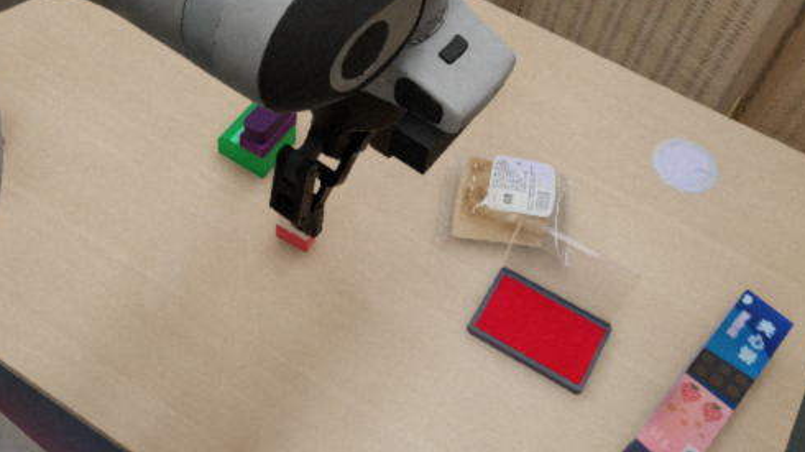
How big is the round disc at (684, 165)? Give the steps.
Real size ≈ 7.6 cm
Edge pixels: (654, 150), (716, 181)
Size in pixels = √((716 − 654)² + (181 − 150)²) = 69 px
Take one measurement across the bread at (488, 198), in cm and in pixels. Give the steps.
Real size ≈ 14.5 cm
Edge pixels: (443, 198), (573, 198)
Size in pixels = 573 − 443 = 130 px
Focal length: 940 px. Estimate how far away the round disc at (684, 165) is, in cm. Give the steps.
Depth = focal length × real size ÷ size in pixels = 940 × 7.6 ÷ 69 = 103.5 cm
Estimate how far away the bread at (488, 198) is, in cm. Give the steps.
Depth = focal length × real size ÷ size in pixels = 940 × 14.5 ÷ 130 = 104.8 cm
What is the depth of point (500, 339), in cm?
92.9
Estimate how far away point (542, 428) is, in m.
0.889
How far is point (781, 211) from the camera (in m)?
1.056
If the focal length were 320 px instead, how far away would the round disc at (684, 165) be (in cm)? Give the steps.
Depth = focal length × real size ÷ size in pixels = 320 × 7.6 ÷ 69 = 35.2 cm
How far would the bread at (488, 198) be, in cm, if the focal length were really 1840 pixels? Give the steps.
Depth = focal length × real size ÷ size in pixels = 1840 × 14.5 ÷ 130 = 205.2 cm
